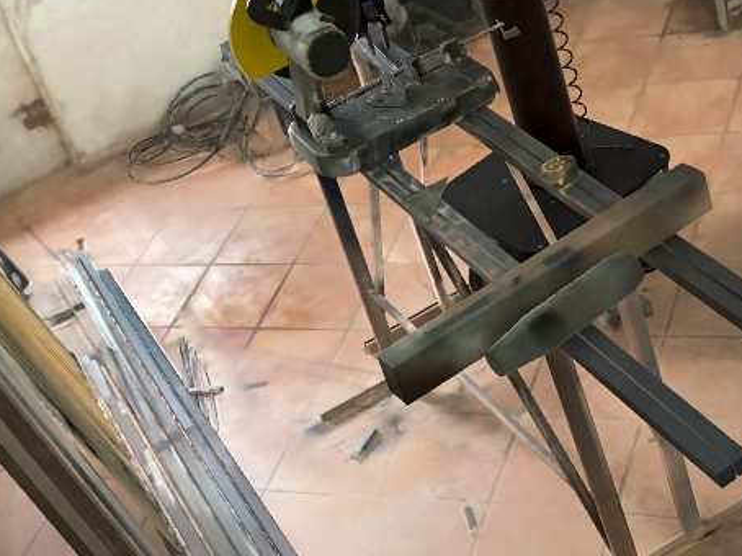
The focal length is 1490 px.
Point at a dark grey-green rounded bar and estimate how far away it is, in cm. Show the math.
Position in the image: (518, 349)
Edges: (490, 367), (638, 260)
Apparent size = sqrt((638 - 490)**2 + (367 - 260)**2) = 183 px
True size ~ 32.9 cm
Distance = focal length * true size / apparent size = 1490 * 32.9 / 183 = 267.9 cm
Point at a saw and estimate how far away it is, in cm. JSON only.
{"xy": [312, 25], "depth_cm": 313.1}
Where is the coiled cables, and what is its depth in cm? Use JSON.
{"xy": [213, 138], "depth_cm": 556.6}
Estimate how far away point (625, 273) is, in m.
2.602
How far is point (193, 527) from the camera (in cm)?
390.9
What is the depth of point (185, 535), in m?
3.892
